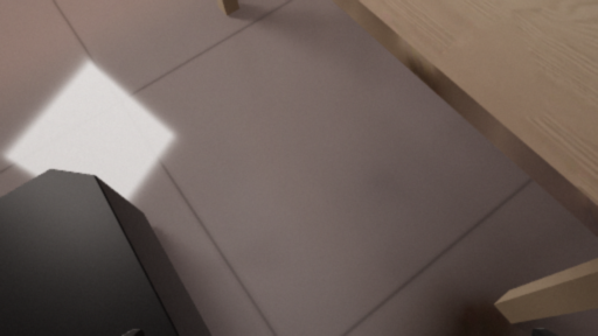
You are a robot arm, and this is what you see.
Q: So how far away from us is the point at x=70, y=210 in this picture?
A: around 68.6 cm
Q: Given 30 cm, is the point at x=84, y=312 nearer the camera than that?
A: no
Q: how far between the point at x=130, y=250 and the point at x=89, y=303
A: around 9.5 cm
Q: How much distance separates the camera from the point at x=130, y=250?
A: around 65.0 cm
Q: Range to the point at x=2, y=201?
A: around 70.1 cm
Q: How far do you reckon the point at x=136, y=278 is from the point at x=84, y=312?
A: around 8.6 cm
